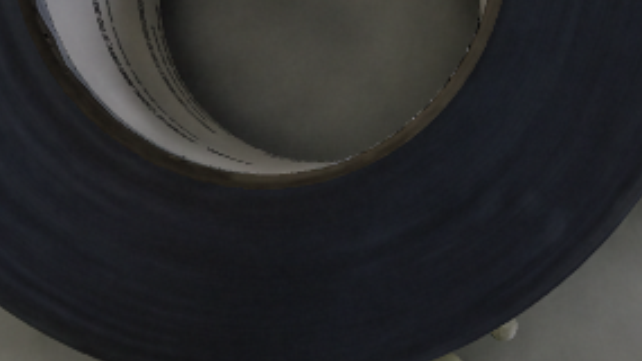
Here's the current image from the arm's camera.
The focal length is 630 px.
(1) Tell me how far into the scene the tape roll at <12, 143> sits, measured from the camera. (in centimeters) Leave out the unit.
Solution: 11.8
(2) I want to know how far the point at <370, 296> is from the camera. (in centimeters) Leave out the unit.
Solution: 10.7
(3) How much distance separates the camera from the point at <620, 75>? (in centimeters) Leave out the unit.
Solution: 9.6
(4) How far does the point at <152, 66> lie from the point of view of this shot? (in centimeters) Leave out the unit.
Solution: 14.9
